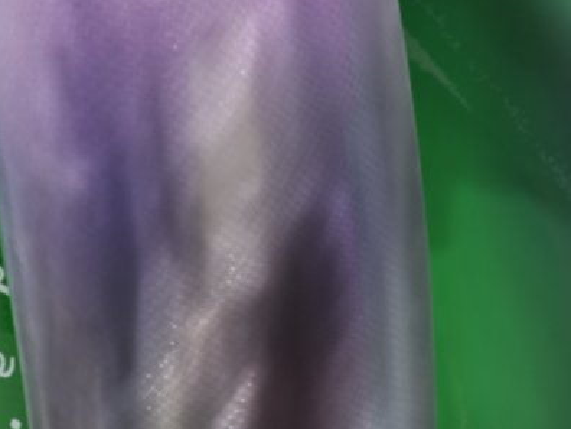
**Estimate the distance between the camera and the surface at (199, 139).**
7.0 cm.

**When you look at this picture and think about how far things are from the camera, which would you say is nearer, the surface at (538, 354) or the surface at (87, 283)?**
The surface at (87, 283).

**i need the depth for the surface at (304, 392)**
7.8 cm.

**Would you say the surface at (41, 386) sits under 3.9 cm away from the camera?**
No.

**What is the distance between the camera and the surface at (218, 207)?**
7.2 cm.

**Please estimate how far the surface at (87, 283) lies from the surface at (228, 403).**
1.4 cm.

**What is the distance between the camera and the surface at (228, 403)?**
7.6 cm.

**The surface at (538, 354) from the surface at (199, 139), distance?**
7.8 cm.

